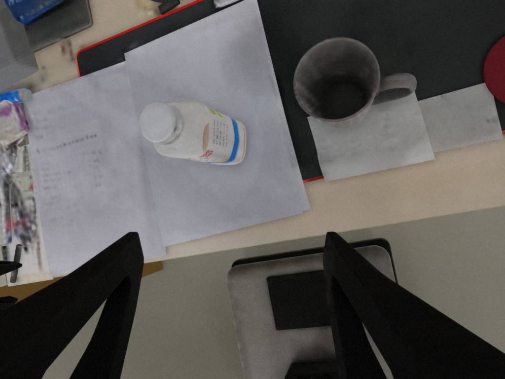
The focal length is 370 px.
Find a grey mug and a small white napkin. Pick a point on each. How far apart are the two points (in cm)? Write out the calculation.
Grey mug: at (352, 69), depth ≈ 42.8 cm
Small white napkin: at (464, 122), depth ≈ 42.5 cm
Difference in the image plane ≈ 14.0 cm
Depth difference = 42.8 - 42.5 = 0.3 cm
Straight-line distance = √(difference in the image plane² + depth difference²) = √(14.0² + 0.3²) = 14.0 cm
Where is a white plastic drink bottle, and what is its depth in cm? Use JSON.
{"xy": [226, 138], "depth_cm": 43.1}
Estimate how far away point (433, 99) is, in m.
0.434
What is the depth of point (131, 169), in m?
0.561
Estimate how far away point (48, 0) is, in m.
0.572
